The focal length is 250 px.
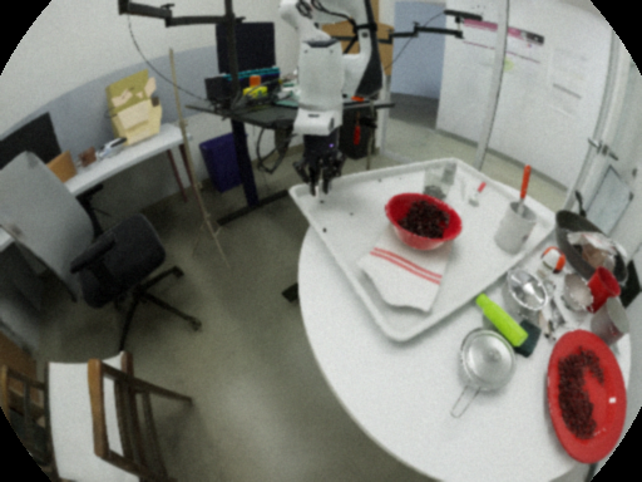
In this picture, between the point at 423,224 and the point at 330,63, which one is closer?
the point at 330,63

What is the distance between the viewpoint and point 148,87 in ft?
3.636

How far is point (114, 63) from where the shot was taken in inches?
40.19

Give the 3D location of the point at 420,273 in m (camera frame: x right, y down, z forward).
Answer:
(0.177, 0.057, 0.415)

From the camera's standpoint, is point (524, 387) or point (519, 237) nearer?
point (524, 387)

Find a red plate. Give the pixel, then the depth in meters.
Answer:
[583, 339], 0.252 meters

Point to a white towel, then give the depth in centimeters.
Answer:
(406,281), 39.7 centimeters

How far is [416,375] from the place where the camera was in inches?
11.41

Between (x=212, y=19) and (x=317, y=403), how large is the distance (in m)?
1.433

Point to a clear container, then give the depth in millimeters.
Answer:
[438,185], 561 millimeters

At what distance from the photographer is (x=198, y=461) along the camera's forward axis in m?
0.622

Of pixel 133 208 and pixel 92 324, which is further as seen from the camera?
pixel 133 208

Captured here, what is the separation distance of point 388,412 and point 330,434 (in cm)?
72.8

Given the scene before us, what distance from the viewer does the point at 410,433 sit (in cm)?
23.0

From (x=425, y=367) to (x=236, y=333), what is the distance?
1.013 metres

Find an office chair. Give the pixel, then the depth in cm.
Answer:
[134, 255], 87.0 cm

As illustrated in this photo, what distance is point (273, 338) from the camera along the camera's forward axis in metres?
1.088

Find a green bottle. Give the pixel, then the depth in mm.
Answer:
(509,330), 281 mm

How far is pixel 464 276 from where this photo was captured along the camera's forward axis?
41.4 centimetres

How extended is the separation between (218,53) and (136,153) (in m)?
0.697

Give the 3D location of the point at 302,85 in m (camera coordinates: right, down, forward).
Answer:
(-0.034, -0.286, 0.397)

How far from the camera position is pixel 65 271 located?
619mm
